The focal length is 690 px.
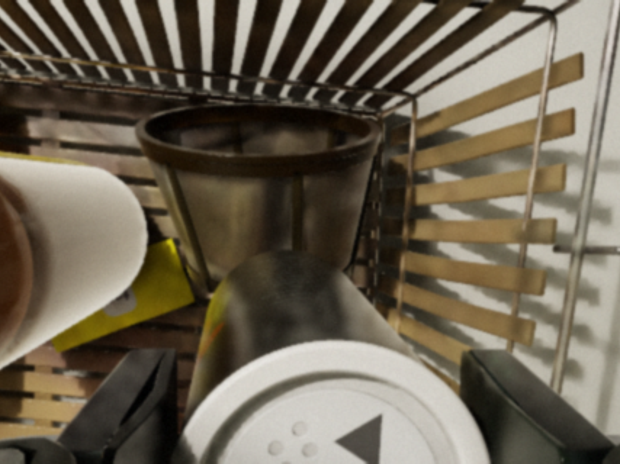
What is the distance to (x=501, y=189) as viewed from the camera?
237mm

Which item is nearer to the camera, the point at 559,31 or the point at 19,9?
the point at 19,9

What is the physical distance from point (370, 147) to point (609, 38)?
0.078 m

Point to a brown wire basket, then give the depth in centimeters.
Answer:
(571,68), 21.1 centimeters

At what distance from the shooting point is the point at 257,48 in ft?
0.826

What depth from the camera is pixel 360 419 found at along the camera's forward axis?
8.6 cm

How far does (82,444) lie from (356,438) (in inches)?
1.36

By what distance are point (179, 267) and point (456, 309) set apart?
119mm

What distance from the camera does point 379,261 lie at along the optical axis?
309 millimetres

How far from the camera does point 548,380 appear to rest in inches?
12.47

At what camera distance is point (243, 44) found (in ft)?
0.972

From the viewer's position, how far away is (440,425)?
0.088 m

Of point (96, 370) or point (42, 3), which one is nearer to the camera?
point (42, 3)

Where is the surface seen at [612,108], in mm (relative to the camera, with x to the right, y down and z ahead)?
(130, -54, 301)

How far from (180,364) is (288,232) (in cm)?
11.2

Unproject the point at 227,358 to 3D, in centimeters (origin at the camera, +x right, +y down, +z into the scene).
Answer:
(-1.1, 1.7, 9.4)

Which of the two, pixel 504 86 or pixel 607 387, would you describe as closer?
pixel 504 86

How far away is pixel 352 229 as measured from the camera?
0.248 metres
